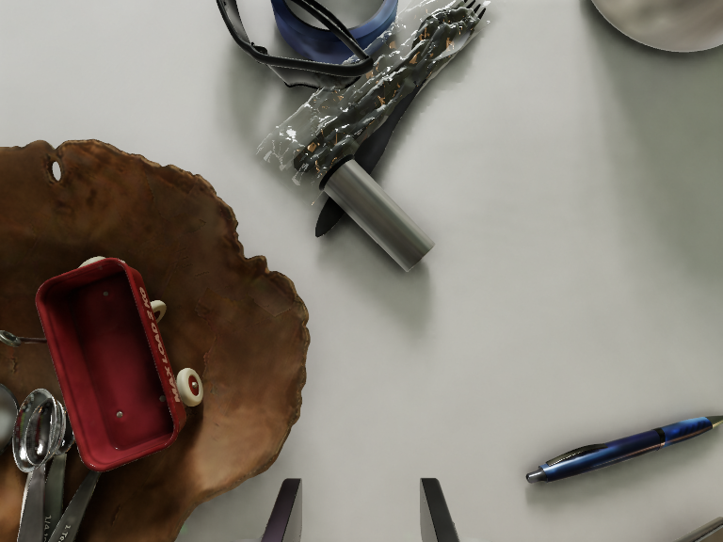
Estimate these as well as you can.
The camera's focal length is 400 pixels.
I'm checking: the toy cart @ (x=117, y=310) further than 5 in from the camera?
Yes.
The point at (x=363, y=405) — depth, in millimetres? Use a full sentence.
Looking through the camera, the point at (x=363, y=405) is about 259 mm away.
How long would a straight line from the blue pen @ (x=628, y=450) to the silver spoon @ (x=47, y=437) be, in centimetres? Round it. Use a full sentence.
The distance from the blue pen @ (x=628, y=450) to the silver spoon @ (x=47, y=437) is 35 cm.
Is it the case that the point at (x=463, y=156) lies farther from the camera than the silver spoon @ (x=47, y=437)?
Yes.
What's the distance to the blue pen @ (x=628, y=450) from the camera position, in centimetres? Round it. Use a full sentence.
The estimated depth of the blue pen @ (x=628, y=450) from the camera is 25 cm.
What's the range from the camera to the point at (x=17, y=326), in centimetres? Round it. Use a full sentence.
The point at (x=17, y=326) has a depth from the camera of 24 cm.
